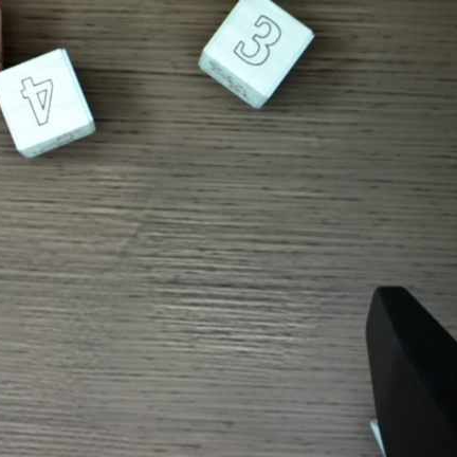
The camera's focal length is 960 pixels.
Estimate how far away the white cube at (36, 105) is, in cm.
34.4
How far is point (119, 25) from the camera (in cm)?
37.9
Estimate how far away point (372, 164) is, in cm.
37.7
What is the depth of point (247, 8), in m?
0.349
